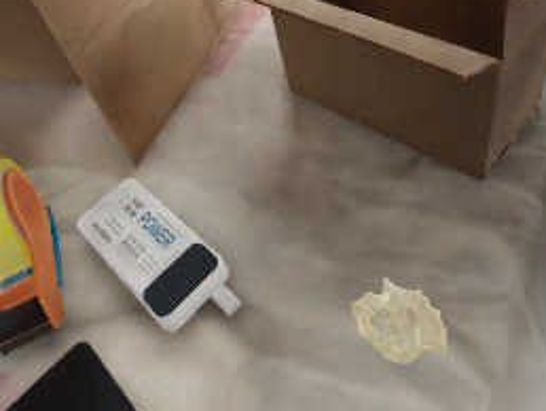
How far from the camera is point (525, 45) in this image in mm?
381

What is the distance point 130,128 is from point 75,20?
0.129 m

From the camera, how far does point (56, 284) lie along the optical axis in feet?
1.590

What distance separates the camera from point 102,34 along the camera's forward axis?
47.1 centimetres

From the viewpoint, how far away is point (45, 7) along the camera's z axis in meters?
0.403

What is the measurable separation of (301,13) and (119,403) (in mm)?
314

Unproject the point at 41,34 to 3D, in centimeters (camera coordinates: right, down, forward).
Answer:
(-26.8, -19.6, 59.4)

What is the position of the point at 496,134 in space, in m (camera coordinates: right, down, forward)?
(0.170, -0.058, 0.434)

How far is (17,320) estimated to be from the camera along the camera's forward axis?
1.483 ft

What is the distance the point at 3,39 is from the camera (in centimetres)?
62.7

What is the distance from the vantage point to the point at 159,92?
1.848 feet

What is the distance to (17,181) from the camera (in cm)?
50.3
